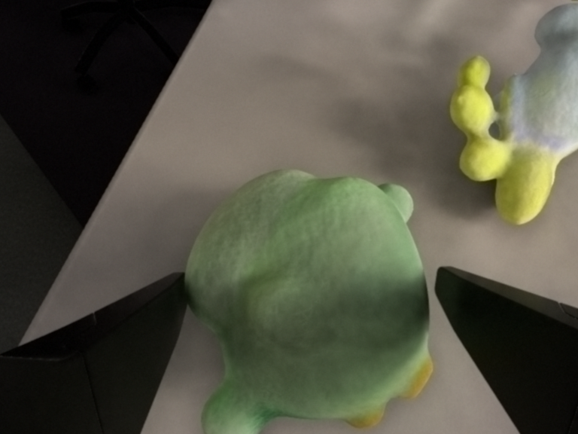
The lateral correction needed for the blue-grey yellow toy at (543, 108) is to the right.
The fingertips lie closer to one of the spot at (98, 241) and the spot at (451, 38): the spot at (98, 241).
Seen from the hand camera, aiming at the blue-grey yellow toy at (543, 108) calls for a shift up.
